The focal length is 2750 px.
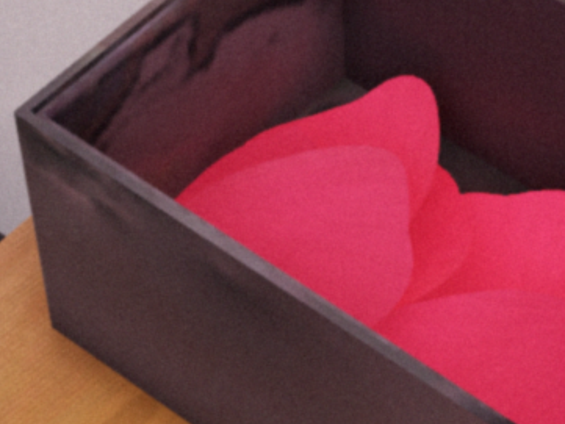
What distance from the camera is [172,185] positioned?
0.414 meters

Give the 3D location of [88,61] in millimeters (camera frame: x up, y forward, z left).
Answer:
(21, 382, 27)

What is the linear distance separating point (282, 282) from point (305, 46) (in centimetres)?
7.8

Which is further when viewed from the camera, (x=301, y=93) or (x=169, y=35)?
(x=301, y=93)

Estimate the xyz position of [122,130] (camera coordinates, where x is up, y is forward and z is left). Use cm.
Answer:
(1.2, 39.6, 2.3)

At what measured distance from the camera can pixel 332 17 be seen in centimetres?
42.7

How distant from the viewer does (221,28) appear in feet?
1.321

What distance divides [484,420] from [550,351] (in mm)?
49

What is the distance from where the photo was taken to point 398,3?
1.365 feet

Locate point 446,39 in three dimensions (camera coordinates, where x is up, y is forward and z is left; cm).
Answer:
(2.6, 41.3, -2.5)

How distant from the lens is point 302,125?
425 millimetres

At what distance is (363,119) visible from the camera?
421mm

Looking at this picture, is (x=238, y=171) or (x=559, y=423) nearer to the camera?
(x=559, y=423)

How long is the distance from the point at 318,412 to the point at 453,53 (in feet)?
0.234

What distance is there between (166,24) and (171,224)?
39 mm

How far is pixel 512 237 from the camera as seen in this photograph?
1.347ft

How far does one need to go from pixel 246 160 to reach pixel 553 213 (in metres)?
0.047

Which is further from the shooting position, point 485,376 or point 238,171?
point 238,171

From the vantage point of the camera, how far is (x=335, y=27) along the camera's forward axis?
0.429 metres

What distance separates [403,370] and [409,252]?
0.145 feet

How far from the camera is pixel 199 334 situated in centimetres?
37.9
